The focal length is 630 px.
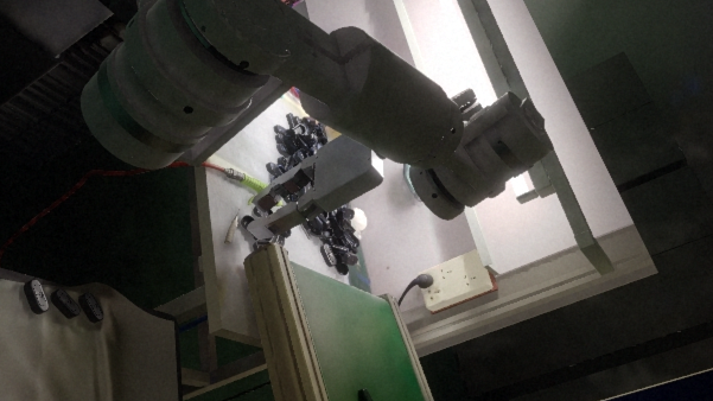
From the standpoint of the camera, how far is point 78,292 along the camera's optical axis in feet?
3.557

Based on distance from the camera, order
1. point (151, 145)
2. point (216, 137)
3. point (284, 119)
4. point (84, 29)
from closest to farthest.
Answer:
1. point (151, 145)
2. point (216, 137)
3. point (84, 29)
4. point (284, 119)

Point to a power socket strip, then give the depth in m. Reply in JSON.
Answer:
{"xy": [462, 272], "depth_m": 1.490}

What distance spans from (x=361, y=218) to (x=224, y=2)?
1254 millimetres

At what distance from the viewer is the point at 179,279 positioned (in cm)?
216.7

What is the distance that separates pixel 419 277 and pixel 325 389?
52.8 cm

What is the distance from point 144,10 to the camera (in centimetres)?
49.6

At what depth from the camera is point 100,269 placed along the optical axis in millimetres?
1870

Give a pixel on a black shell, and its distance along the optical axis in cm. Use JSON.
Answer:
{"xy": [40, 298], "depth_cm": 99.6}

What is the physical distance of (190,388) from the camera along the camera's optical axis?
71.22 inches

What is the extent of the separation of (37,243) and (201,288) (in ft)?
2.272

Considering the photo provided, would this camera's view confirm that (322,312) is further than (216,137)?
Yes

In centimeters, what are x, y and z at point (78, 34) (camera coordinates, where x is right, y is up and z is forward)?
(-40.3, 24.0, 89.3)

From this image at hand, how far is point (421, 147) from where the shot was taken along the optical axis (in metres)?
0.626

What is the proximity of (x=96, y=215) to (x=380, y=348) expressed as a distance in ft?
3.625

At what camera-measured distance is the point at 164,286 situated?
6.838ft

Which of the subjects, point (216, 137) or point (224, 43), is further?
point (216, 137)

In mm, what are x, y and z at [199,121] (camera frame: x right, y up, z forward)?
(-128, 64, 507)

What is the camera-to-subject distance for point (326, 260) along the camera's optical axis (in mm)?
1476
